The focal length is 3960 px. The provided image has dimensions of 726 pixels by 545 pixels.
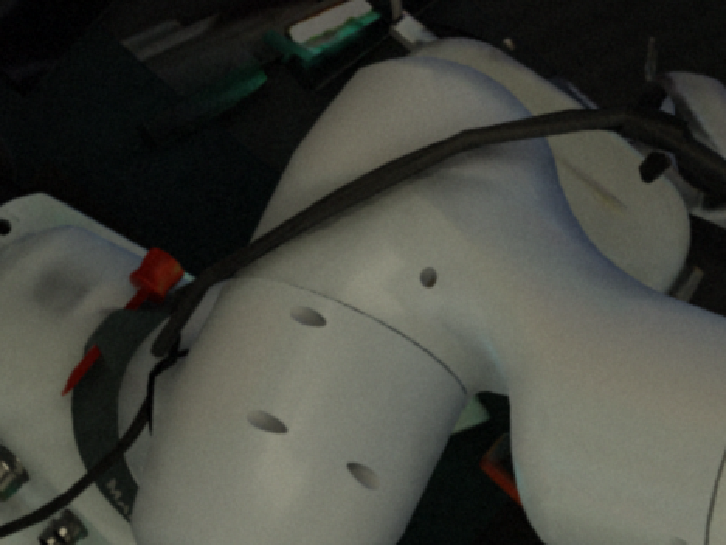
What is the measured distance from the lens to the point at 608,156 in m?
1.852

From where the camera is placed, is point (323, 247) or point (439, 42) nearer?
point (323, 247)

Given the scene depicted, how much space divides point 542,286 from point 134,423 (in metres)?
0.230

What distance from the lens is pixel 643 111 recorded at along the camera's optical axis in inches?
62.16

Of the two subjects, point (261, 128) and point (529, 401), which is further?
point (261, 128)

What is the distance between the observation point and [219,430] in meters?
1.561

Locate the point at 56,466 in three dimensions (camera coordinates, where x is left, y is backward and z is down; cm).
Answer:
(14.2, -183.6, 9.0)

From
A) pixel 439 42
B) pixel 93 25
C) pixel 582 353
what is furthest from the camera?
pixel 93 25

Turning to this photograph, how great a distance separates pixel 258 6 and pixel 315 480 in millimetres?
539

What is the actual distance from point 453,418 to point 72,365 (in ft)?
0.937

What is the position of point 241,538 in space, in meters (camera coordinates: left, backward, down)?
(0.048, -1.549, 0.104)

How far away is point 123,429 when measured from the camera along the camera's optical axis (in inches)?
70.17

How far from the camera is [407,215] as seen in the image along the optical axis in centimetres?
158.0

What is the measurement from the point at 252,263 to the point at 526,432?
147mm

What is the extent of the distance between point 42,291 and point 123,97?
18.5 cm

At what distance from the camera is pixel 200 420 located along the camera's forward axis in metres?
1.569

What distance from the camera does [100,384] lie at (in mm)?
1805

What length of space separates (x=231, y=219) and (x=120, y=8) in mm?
125

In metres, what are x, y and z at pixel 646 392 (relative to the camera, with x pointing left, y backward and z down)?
(-0.108, -1.508, 0.045)

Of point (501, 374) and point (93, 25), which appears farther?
point (93, 25)

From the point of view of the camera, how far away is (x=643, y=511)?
1.505 meters

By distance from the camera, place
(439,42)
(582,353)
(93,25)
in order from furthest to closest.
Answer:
(93,25) > (439,42) > (582,353)

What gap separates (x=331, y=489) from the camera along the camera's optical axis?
1556 mm
